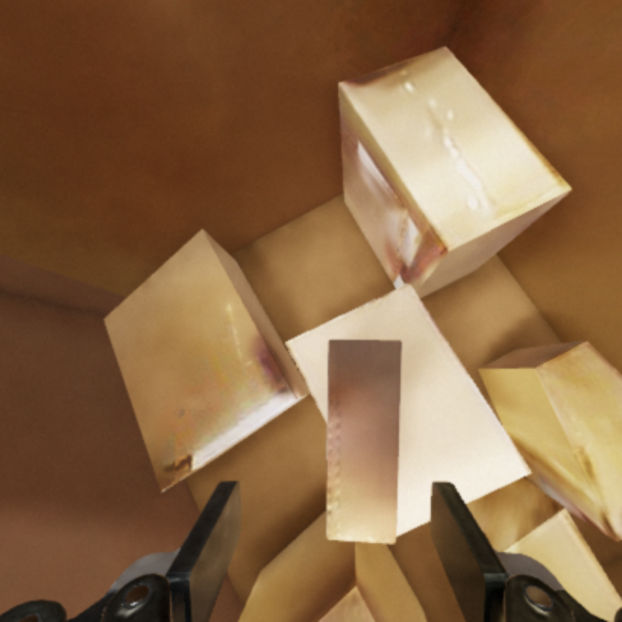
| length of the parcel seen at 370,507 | 5.1 inches. |
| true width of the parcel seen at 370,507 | 1.7 inches. |
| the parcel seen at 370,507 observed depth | 7.0 inches. |
